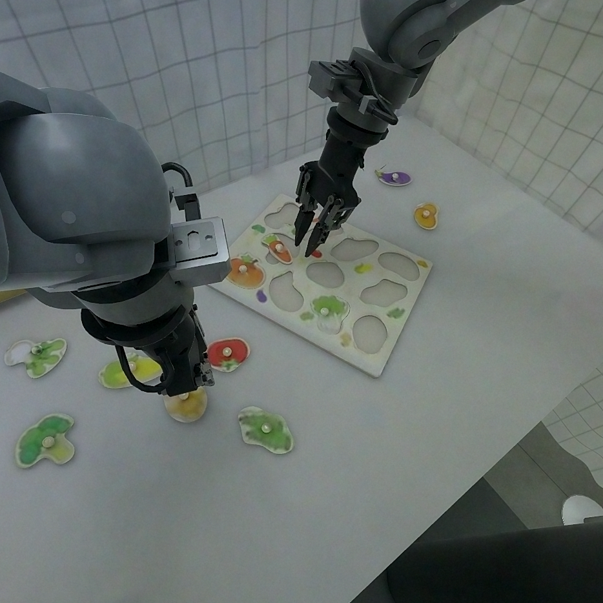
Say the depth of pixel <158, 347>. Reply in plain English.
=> That's 302 mm.
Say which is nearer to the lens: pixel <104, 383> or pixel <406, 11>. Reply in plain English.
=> Should be pixel <406, 11>.
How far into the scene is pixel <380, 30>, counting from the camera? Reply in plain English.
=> Close to 358 mm.
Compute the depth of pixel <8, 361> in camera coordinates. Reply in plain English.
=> I'd say 491 mm.
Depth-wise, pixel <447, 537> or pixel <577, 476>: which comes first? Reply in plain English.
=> The closer one is pixel <447, 537>.
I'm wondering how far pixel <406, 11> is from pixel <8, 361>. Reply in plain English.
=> They're about 592 mm apart.
